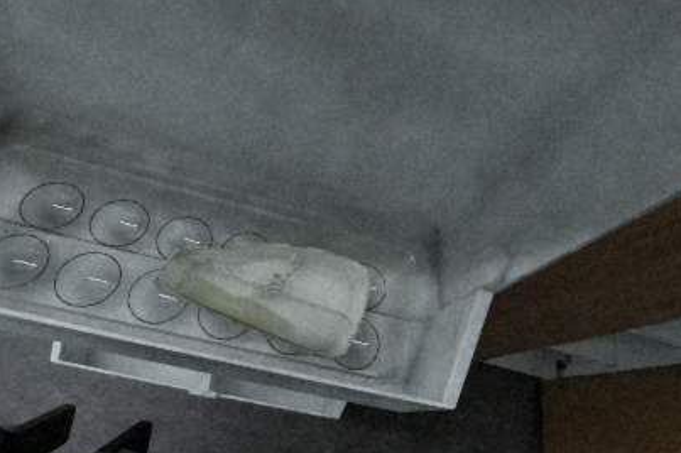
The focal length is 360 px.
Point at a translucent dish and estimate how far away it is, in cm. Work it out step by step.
Position in the image: (298, 310)
Opposite edges: (182, 247), (361, 319)
Apparent size = sqrt((361 - 182)^2 + (319 - 247)^2) = 193 px
True size: about 14.6 cm
Depth = focal length * true size / apparent size = 360 * 14.6 / 193 = 27.2 cm
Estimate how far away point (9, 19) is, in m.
0.240
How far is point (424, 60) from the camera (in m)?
0.216
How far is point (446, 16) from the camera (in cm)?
19.3
